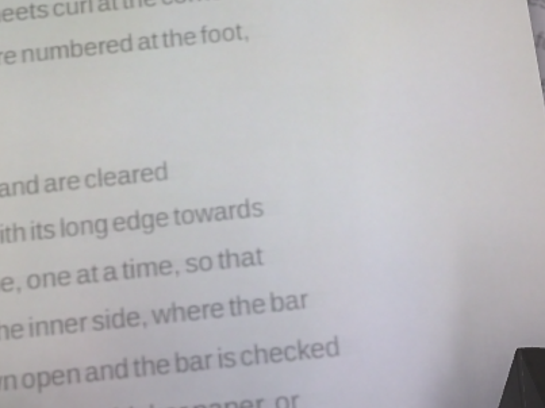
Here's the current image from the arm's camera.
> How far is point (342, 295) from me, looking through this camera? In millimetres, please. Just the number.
135
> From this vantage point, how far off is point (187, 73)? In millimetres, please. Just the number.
142
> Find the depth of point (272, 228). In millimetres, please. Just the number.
137
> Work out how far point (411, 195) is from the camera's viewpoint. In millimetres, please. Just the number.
138
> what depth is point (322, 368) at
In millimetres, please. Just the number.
134
